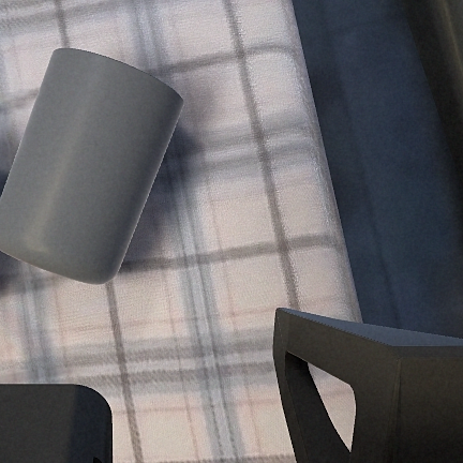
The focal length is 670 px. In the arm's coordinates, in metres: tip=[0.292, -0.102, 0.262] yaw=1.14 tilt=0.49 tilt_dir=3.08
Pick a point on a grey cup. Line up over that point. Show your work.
Grey cup: pixel (122, 121)
Going straight down, the gripper lands at: (189, 323)
Gap right in the picture ≈ -0.023 m
Gap up in the picture ≈ 0.095 m
Picture right, in the arm's axes = (cos(yaw), sin(yaw)) = (cos(1.14), sin(1.14)) = (0.418, 0.909)
Picture up, in the arm's axes = (-sin(yaw), cos(yaw)) = (-0.909, 0.418)
Move = gap right × picture right + gap up × picture up = -0.023 × (0.418, 0.909) + 0.095 × (-0.909, 0.418) = (-0.096, 0.019) m
New position = tip + move = (0.292, -0.102) + (-0.096, 0.019) = (0.196, -0.083) m
Length of the move = √((-0.096)² + 0.019²) = 0.098 m
Already lined up (within 0.02 m)? 0.098 ≥ 0.02, so no
